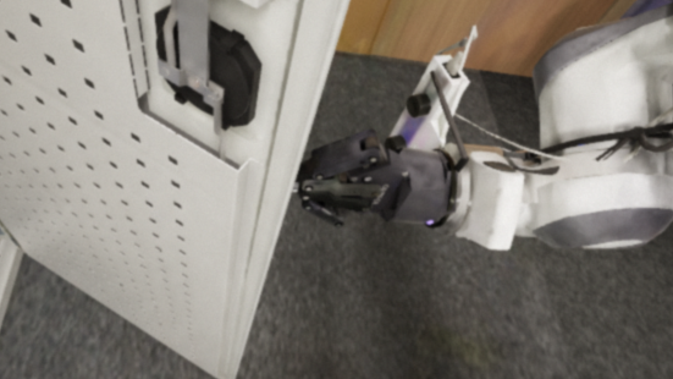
Calculate the distance from point <33, 105> to point <319, 12>. Answer in meters. Round it. Just the number.
Answer:
0.36
Calculate the distance from point <203, 37> to point <569, 297>. Answer in meters. Round it. Just the number.
Answer:
1.53
Calculate the distance from point <225, 237> to point <315, 237>. Answer in meters. Round it. Just the number.
Answer:
0.94
Tell me the distance from the camera to point <315, 237>. Answer in meters. Round it. Just the number.
Answer:
1.38
Please report the distance between the lens and point <33, 105>. Answer in meters. Round it. Just the number.
Answer:
0.44
closest to cam between point <203, 37> and point <319, 12>?
Answer:
point <319, 12>
